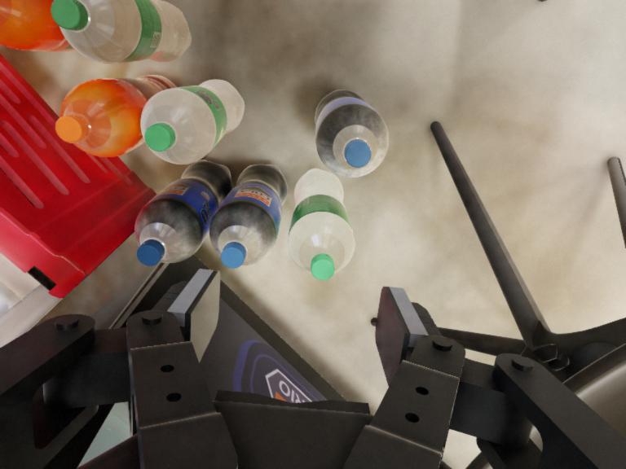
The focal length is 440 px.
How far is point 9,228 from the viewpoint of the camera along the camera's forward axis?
0.47 metres

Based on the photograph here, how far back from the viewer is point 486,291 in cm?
93.8

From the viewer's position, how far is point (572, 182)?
84.8 cm

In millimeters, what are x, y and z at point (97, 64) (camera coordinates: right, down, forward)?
(-383, -302, 779)

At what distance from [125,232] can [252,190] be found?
18.3 centimetres

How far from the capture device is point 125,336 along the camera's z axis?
11.1 cm

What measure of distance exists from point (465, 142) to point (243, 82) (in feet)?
1.39

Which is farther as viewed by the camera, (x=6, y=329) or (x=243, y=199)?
(x=243, y=199)

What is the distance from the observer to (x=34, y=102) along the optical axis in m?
0.64

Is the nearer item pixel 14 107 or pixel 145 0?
pixel 145 0

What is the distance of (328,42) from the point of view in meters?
0.76

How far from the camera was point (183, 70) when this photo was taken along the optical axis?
78.0 cm

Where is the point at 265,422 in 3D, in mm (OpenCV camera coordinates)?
(-9, 35, 80)

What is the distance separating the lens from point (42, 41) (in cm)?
52.5

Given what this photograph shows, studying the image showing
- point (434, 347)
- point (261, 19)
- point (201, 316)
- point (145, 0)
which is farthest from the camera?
point (261, 19)

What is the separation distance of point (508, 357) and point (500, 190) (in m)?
0.82

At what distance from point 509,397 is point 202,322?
86mm

